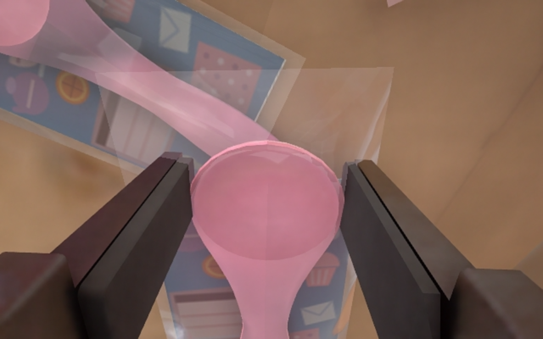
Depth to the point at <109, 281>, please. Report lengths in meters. It's about 0.04 m away.
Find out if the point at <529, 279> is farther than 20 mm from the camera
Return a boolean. true
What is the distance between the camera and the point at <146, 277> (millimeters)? Looks like 46 mm.
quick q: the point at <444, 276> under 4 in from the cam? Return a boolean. true
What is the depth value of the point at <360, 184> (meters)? I'd estimate 0.06 m.
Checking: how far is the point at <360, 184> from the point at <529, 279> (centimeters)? It comes to 3 cm.
